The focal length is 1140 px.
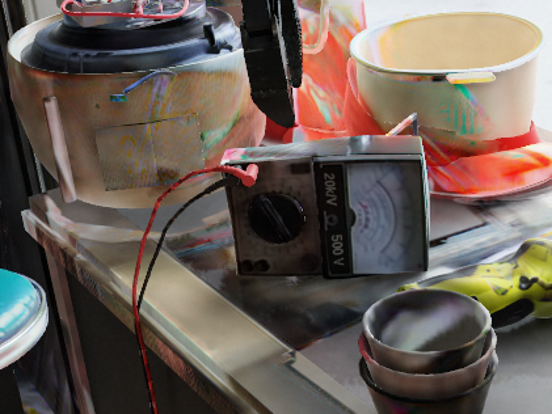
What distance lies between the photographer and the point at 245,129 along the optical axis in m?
1.069

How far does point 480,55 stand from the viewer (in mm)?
1196

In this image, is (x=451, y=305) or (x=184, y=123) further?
(x=184, y=123)

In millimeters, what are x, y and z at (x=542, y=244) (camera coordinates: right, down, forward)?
(201, 28, 856)

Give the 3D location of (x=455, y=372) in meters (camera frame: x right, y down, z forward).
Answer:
(0.111, 0.102, 0.702)

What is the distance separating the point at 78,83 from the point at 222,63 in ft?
0.412

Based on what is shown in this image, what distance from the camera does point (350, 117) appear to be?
1128mm

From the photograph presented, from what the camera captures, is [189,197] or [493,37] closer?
[189,197]

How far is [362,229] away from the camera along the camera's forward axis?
36.97 inches

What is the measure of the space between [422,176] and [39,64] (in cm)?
38.1

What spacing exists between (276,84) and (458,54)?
16.88 inches

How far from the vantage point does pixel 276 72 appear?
0.826m

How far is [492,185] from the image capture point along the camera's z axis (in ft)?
3.454

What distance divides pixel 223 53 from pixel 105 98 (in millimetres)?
126

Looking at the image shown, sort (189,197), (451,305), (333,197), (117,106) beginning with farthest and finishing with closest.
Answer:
(189,197), (117,106), (333,197), (451,305)

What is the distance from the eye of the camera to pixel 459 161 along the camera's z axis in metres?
1.060

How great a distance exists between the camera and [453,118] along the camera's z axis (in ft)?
3.446
